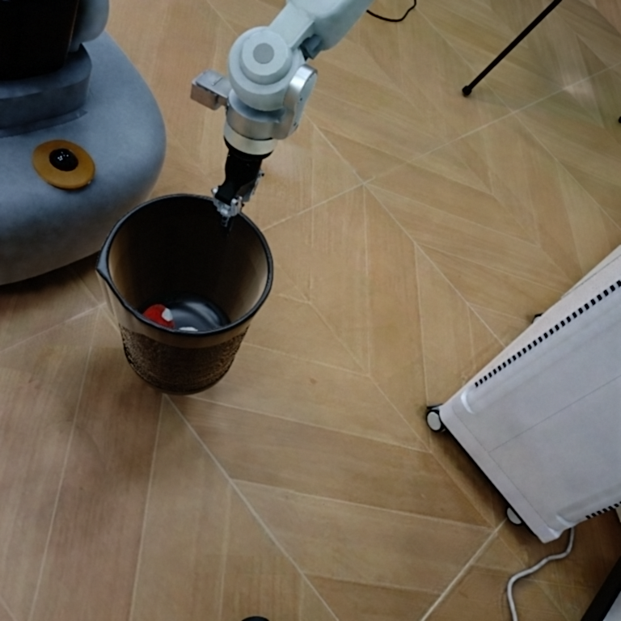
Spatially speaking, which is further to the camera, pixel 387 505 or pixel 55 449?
pixel 387 505

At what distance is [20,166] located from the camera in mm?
1116

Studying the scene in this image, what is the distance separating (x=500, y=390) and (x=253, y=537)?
521 millimetres

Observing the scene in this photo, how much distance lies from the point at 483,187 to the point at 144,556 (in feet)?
4.628

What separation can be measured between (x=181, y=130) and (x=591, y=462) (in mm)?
1110

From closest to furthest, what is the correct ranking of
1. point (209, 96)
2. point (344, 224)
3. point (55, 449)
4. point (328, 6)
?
point (328, 6) → point (209, 96) → point (55, 449) → point (344, 224)

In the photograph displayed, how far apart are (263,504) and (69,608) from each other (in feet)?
1.181

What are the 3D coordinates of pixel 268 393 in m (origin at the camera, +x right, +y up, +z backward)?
(-0.080, -0.160, -1.421)

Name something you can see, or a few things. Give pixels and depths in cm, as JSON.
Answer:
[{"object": "white cable", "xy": [555, 557], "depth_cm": 151.3}, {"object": "dark container", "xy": [196, 263], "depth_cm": 121.2}]

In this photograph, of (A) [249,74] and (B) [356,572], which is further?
(B) [356,572]

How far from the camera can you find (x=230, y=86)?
0.952 m

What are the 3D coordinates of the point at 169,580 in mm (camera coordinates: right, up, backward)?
(-221, -423, -1158)

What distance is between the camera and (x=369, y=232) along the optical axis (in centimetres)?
178.8

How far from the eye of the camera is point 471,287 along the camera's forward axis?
6.073 feet

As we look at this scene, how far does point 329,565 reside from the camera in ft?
4.236

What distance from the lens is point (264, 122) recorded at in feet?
3.025

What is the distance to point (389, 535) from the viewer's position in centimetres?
137.5

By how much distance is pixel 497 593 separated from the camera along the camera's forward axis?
1.415 metres
